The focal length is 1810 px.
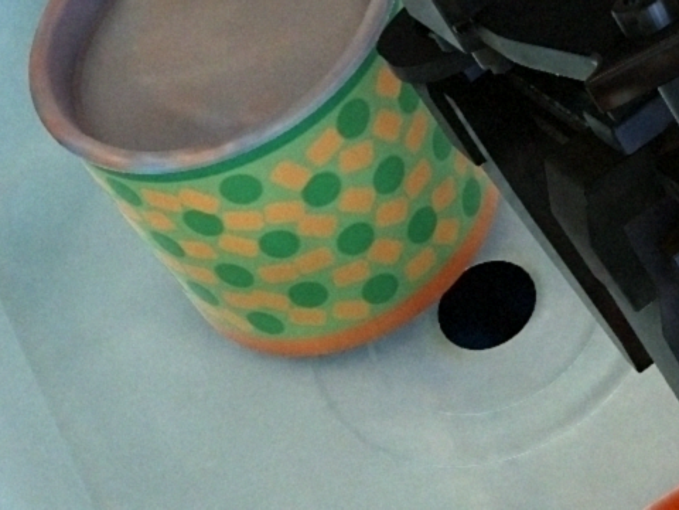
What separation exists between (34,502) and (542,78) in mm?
114

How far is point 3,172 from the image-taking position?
37.0 centimetres

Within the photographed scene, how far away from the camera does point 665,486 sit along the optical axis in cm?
27.6

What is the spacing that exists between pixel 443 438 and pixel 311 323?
30mm

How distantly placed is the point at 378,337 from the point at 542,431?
0.126ft

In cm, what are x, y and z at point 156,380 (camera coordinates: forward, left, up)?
(32.6, 3.3, -2.3)

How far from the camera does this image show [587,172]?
18.1 centimetres

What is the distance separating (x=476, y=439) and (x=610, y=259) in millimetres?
117

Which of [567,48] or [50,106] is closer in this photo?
[567,48]

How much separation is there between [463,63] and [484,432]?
0.319 ft

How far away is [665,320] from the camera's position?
0.186m

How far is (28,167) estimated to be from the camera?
0.371 meters

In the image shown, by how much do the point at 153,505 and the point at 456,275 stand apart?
6.5 centimetres

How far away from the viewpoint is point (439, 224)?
301mm

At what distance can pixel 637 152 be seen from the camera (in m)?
0.179

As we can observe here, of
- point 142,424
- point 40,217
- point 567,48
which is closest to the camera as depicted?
point 567,48

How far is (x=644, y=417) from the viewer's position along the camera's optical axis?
0.284 meters

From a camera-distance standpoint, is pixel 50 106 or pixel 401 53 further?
pixel 50 106

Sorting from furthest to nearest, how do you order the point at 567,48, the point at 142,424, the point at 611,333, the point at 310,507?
1. the point at 142,424
2. the point at 310,507
3. the point at 611,333
4. the point at 567,48

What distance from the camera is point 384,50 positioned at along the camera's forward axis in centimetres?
22.8

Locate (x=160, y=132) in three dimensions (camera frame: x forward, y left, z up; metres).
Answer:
(0.288, 0.028, 0.019)

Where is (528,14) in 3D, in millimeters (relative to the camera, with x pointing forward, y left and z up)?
(183, -19, 24)

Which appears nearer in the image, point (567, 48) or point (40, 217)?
point (567, 48)
